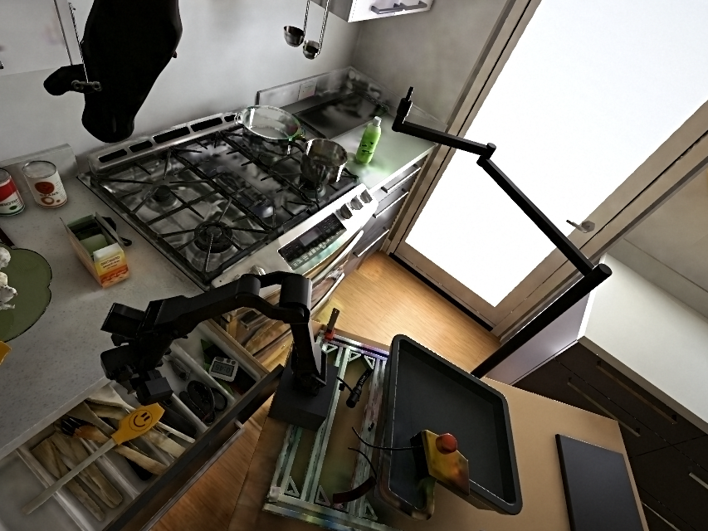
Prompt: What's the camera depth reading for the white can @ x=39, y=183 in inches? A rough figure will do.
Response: 40

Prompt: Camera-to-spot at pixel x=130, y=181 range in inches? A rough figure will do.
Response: 46

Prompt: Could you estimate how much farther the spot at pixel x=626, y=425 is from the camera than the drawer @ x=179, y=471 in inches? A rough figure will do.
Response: 25

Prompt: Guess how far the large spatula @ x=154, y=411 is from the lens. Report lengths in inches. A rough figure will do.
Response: 36

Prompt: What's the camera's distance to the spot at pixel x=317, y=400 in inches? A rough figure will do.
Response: 38

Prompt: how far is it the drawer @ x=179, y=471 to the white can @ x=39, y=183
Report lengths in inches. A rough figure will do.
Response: 33

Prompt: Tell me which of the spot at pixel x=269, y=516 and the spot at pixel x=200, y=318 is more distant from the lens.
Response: spot at pixel x=269, y=516

